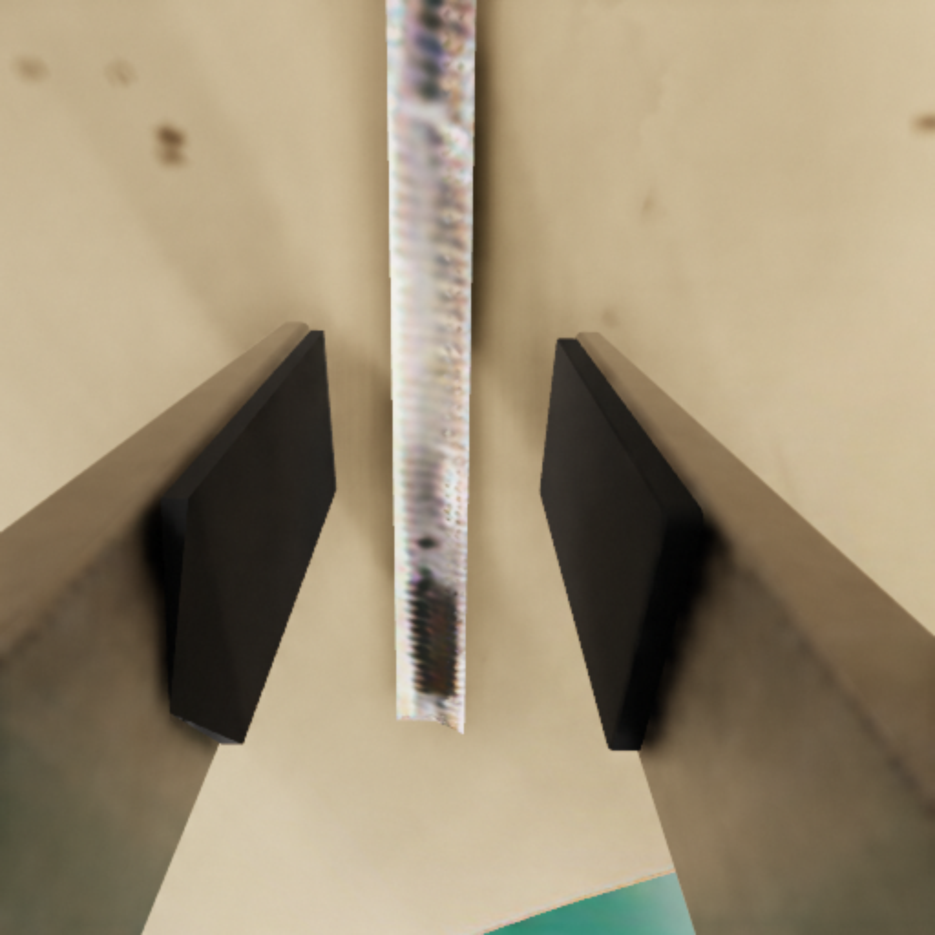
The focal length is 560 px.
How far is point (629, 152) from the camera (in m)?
0.092
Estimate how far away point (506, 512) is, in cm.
11.3
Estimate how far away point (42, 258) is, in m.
0.095
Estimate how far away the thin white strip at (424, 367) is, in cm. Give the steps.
Actual size ≈ 1.3 cm
Endpoints: (393, 367), (469, 367)
Size in pixels = 469 − 393 = 76 px
Depth = focal length × actual size ÷ size in pixels = 560 × 1.3 ÷ 76 = 9.6 cm
